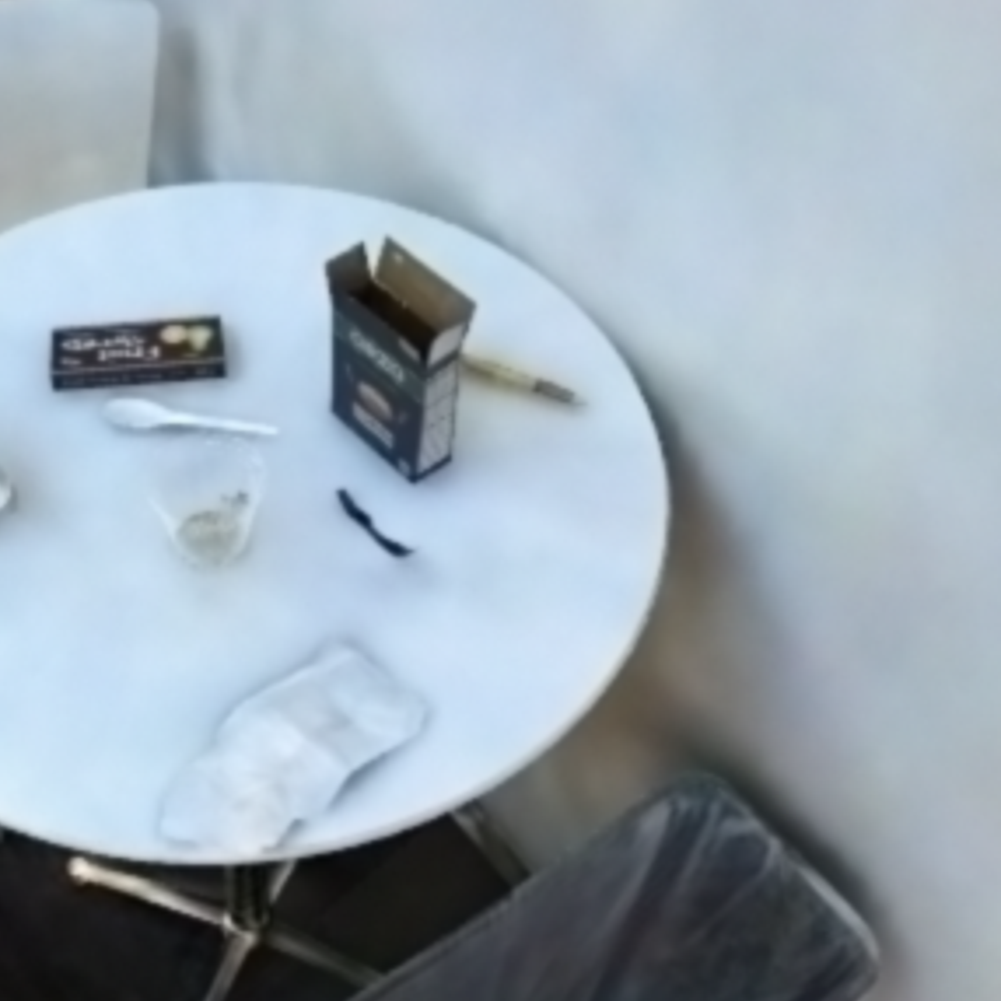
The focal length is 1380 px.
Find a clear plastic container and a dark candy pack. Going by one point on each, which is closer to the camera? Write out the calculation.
Clear plastic container: at (194, 474), depth ~ 108.8 cm
Dark candy pack: at (148, 341), depth ~ 121.9 cm
Depths: 108.8 < 121.9
Answer: clear plastic container
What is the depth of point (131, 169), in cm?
179.6
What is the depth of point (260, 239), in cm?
134.8
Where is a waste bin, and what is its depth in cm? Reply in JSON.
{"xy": [694, 957], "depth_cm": 140.6}
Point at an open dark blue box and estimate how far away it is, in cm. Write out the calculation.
Pixel: (386, 393)
Edge pixels: (398, 241), (410, 482)
Apparent size = sqrt((410 - 398)**2 + (482 - 241)**2) = 241 px
Real size ~ 19.7 cm
Distance = focal length * real size / apparent size = 1380 * 19.7 / 241 = 112.8 cm
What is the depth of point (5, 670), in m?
1.009
